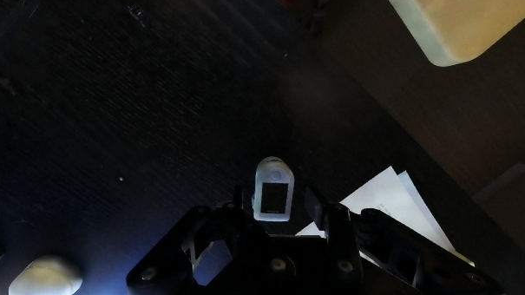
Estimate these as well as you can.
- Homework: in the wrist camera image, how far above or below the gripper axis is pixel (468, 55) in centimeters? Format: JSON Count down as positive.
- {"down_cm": -12.2}
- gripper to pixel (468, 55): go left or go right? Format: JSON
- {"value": "right"}
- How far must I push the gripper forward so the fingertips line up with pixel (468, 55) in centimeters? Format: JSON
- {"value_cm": 2.2}
